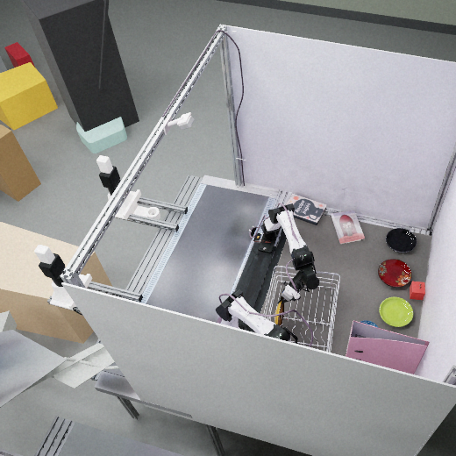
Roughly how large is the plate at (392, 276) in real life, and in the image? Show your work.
Actual size ≈ 15.9 cm
Edge pixels: (383, 261), (406, 284)
Size in the image = √((406 - 383)² + (284 - 261)²) = 33 px
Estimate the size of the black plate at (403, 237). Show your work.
Actual size ≈ 15.1 cm
Edge pixels: (385, 240), (416, 240)
Size in the image = 416 - 385 = 31 px
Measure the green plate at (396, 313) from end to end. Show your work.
Actual size ≈ 14.9 cm
Edge pixels: (379, 312), (413, 312)
Size in the image = 413 - 379 = 34 px
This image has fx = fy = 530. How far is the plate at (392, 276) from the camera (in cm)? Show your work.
Depth = focal length · actual size / size in the image = 530 · 15.9 / 33 = 255.4 cm
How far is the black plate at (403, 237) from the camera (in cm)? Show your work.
Depth = focal length · actual size / size in the image = 530 · 15.1 / 31 = 258.2 cm
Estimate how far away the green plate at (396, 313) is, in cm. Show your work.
Depth = focal length · actual size / size in the image = 530 · 14.9 / 34 = 232.3 cm
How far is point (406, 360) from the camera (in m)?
2.07
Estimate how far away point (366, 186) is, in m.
2.63
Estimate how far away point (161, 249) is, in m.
2.64
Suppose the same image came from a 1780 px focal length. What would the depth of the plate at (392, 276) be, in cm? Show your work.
Depth = focal length · actual size / size in the image = 1780 · 15.9 / 33 = 857.6 cm
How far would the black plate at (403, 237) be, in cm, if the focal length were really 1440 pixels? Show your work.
Depth = focal length · actual size / size in the image = 1440 · 15.1 / 31 = 701.4 cm
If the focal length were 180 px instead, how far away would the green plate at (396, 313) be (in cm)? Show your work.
Depth = focal length · actual size / size in the image = 180 · 14.9 / 34 = 78.9 cm
